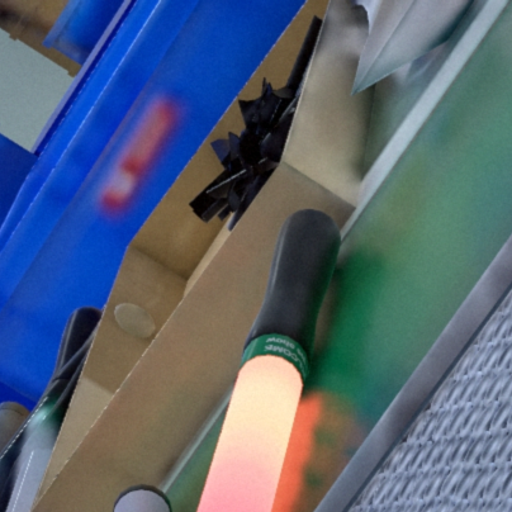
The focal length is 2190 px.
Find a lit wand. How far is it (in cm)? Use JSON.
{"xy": [243, 496], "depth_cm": 83.1}
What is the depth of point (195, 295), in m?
1.094
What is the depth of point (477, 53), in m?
1.027
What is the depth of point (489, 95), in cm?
94.1
